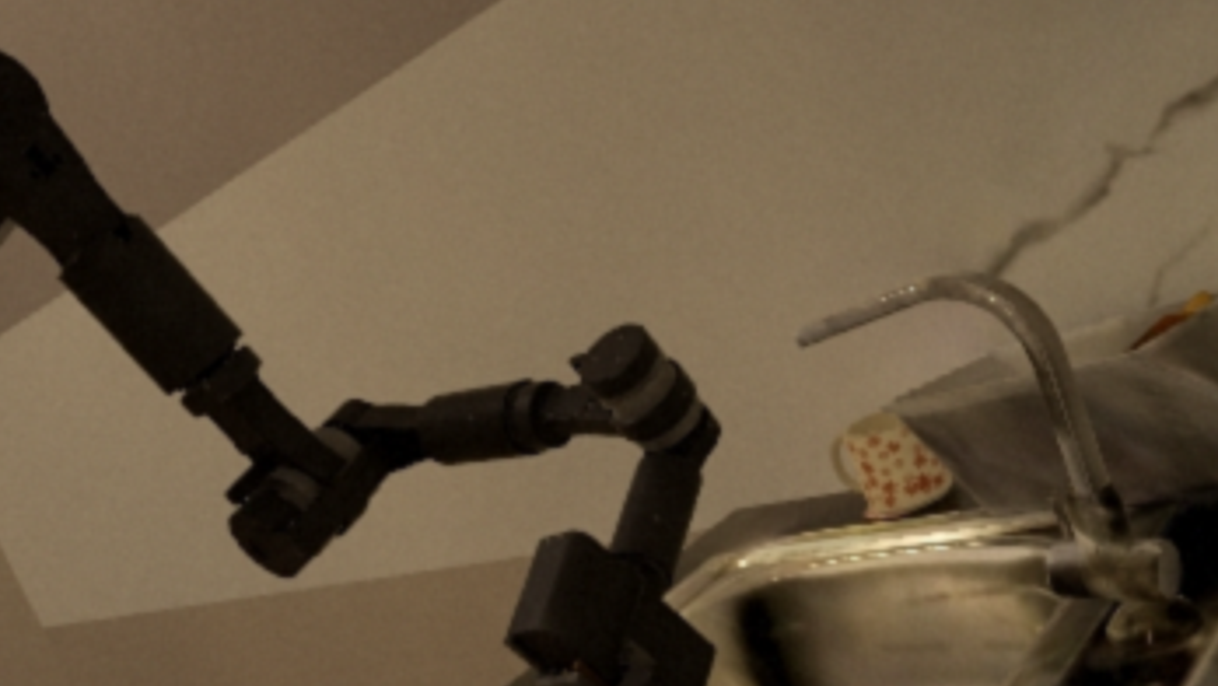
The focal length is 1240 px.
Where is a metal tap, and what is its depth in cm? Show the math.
Location: (1156, 596)
Endpoints: (1101, 487), (1160, 647)
Size in pixels = √((1160 − 1101)² + (647 − 487)²) = 171 px
Physical size ≈ 9.8 cm
Distance from the camera = focal length × physical size ÷ size in pixels = 1240 × 9.8 ÷ 171 = 71.1 cm
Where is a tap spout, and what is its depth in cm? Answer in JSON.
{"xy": [943, 285], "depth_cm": 72.7}
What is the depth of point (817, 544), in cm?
114.0
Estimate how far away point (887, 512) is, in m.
1.15
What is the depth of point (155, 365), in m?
0.99
